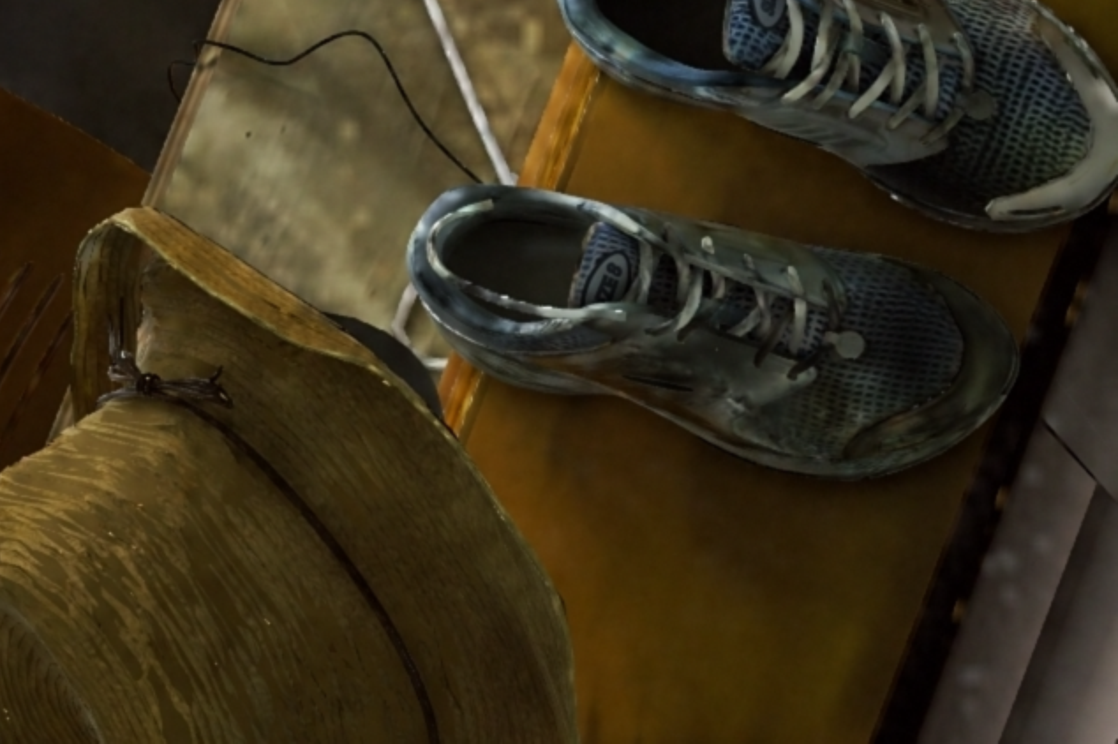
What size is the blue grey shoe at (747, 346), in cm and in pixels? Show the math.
True span ~ 25.6 cm
Edge pixels: (410, 279), (1004, 398)
Span in the image = sqrt((1004 - 410)**2 + (398 - 279)**2) = 606 px
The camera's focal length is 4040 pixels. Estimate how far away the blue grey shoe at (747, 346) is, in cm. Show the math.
Depth = focal length * true span / span in the image = 4040 * 25.6 / 606 = 170.7 cm
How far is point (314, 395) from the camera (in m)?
1.391
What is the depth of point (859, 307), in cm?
171.3
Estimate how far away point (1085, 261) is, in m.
2.168
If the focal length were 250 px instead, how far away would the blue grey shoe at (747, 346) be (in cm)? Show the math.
Depth = focal length * true span / span in the image = 250 * 25.6 / 606 = 10.6 cm
